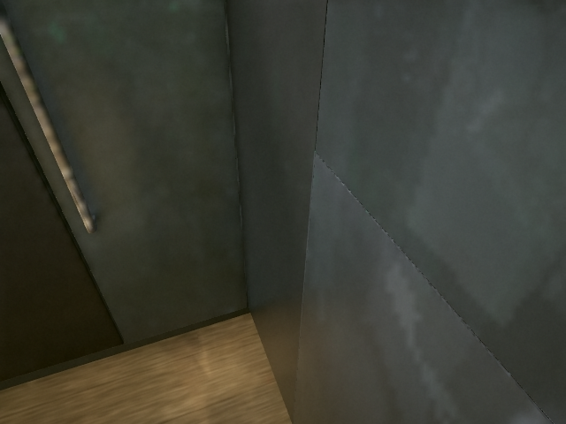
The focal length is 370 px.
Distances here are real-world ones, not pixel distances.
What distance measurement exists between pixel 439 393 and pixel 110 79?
50.1 cm

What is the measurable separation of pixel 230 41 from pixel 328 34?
291mm

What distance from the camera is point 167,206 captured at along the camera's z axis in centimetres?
63.6

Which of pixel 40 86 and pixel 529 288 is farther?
pixel 40 86

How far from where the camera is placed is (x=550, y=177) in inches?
5.12

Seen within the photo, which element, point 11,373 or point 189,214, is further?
point 11,373

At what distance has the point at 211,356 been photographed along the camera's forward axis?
943mm

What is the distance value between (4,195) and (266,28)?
0.432 meters

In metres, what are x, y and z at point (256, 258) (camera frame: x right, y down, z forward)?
(-0.049, 0.084, 0.670)

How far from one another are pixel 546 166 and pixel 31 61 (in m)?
0.527

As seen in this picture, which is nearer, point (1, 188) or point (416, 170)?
point (416, 170)

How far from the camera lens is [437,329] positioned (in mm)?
211

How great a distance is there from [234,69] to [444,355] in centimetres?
44.0

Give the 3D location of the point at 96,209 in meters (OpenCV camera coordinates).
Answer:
(-0.298, -0.004, 0.591)

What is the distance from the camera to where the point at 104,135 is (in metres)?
0.525

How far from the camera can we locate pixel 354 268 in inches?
11.64

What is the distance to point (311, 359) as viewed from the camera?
47.1 cm

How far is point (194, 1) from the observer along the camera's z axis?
464 mm

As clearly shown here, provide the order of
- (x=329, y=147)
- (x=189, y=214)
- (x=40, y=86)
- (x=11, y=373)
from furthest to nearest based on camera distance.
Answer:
(x=11, y=373) → (x=189, y=214) → (x=40, y=86) → (x=329, y=147)

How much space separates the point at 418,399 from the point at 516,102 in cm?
20.0

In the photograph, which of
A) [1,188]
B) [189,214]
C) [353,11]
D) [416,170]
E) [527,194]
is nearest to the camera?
[527,194]

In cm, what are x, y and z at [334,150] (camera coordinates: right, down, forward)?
(3.9, -4.7, 28.2)

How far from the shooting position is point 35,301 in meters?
0.651
